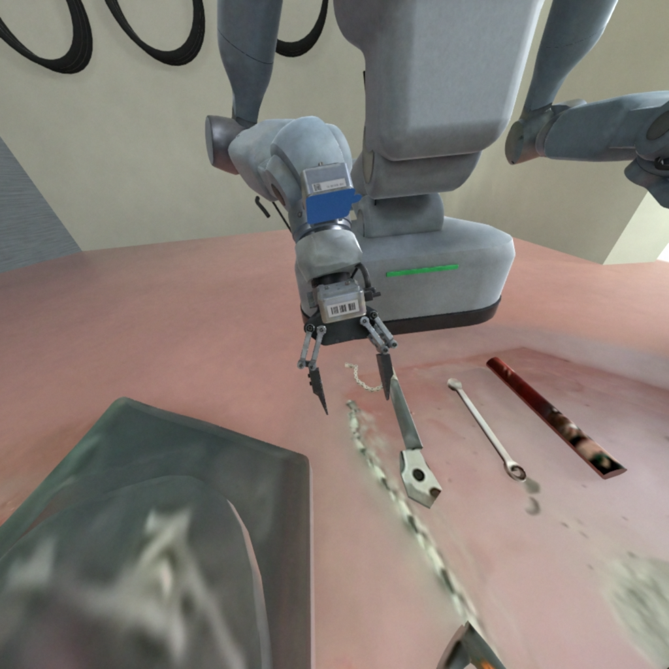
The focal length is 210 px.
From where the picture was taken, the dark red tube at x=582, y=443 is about 0.32 metres away.
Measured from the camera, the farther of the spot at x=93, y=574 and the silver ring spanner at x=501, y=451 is the silver ring spanner at x=501, y=451.
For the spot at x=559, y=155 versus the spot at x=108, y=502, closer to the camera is the spot at x=108, y=502.
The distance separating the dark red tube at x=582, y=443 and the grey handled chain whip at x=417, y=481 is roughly 0.25 metres.
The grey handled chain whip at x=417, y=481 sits 0.32 metres from the camera.
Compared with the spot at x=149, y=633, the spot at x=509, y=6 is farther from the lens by 0.06 metres.
